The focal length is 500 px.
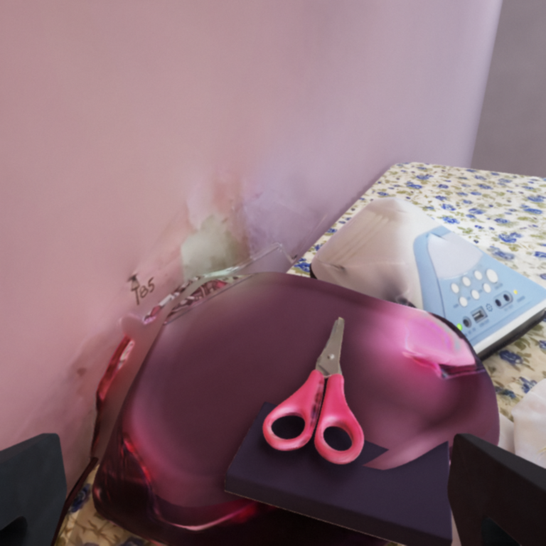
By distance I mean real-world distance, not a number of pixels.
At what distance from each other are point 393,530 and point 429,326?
0.601 ft

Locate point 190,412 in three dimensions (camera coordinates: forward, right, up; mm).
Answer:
(304, -51, -86)

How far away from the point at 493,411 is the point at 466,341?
6.1 centimetres

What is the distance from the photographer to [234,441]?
0.29 m

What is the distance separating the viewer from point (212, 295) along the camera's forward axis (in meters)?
0.40

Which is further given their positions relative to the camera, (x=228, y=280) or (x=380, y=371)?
(x=228, y=280)

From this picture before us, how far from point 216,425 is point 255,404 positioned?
0.03 meters

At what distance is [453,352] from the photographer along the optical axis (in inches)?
13.64

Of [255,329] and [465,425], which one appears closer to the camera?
[465,425]

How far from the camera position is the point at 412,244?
0.49 meters

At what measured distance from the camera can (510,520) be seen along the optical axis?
0.232 ft

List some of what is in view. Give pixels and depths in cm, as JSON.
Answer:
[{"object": "red handled scissors", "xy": [300, 400], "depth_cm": 28.7}]

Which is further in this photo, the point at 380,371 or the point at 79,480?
the point at 79,480

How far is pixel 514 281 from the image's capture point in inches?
20.91

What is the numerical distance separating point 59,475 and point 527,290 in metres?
0.54

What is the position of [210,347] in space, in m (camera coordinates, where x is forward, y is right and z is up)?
(0.348, -0.044, -0.052)

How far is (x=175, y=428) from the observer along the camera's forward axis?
29.5 centimetres

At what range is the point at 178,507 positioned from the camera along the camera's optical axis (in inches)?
10.26
